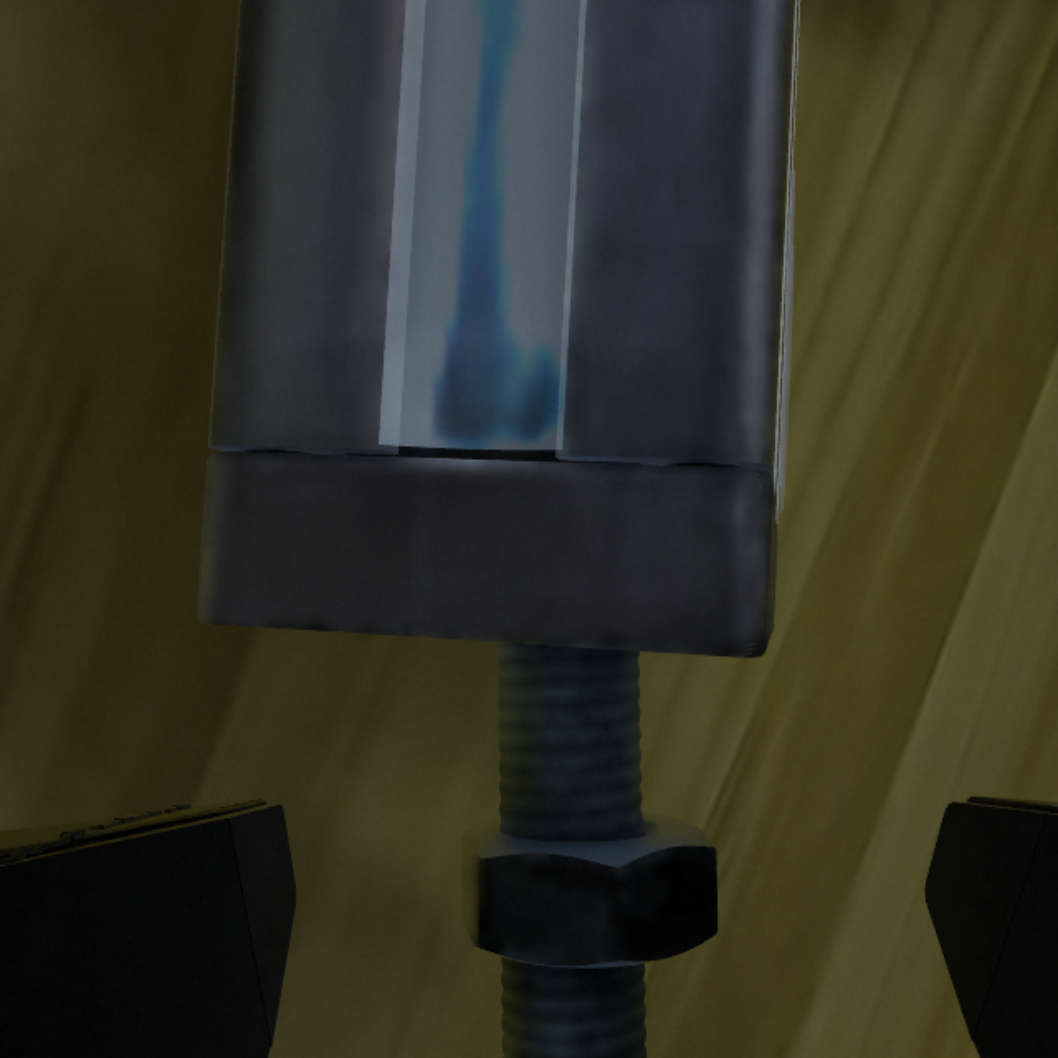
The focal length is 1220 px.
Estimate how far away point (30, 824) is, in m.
0.202
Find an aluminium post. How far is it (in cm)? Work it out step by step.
Position in the image: (417, 202)
Opposite edges: (203, 498), (776, 537)
Span in the image = √((776 − 203)² + (537 − 498)²) = 574 px
Actual span ≈ 2.9 cm
Depth = focal length × actual span / span in the image = 1220 × 2.9 / 574 = 6.2 cm
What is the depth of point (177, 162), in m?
0.197
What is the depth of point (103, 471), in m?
0.199
